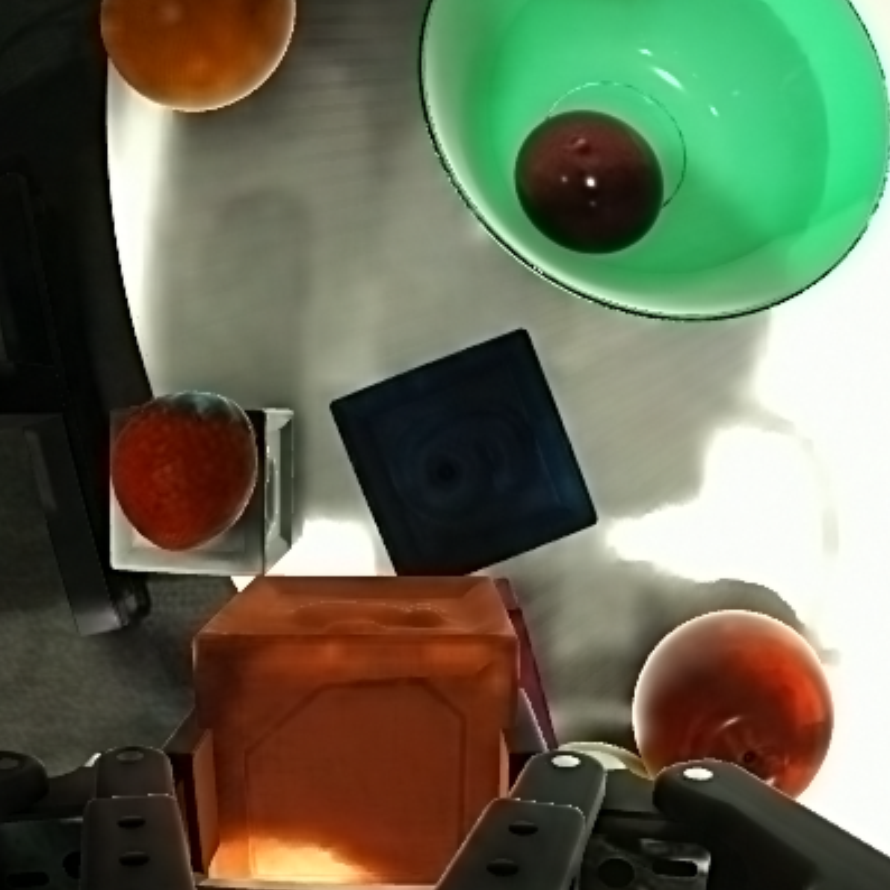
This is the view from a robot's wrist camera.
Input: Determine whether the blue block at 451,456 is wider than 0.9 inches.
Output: Yep
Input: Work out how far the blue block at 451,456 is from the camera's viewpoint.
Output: Looks like 8.5 inches.
